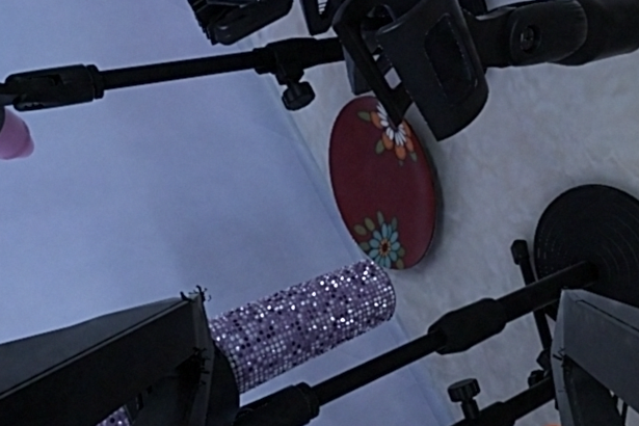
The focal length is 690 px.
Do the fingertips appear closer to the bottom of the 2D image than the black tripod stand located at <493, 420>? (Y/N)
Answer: N
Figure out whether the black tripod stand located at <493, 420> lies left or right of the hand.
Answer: right
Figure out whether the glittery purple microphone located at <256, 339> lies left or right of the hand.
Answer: left
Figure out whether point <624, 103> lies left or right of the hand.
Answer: right
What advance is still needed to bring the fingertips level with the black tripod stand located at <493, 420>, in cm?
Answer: 20.5
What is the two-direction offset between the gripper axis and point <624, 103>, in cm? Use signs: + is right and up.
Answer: [15.0, -3.5]
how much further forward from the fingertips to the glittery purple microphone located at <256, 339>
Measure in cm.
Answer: 14.4
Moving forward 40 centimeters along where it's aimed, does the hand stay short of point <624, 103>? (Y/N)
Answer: N
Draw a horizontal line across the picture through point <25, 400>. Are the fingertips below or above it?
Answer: above
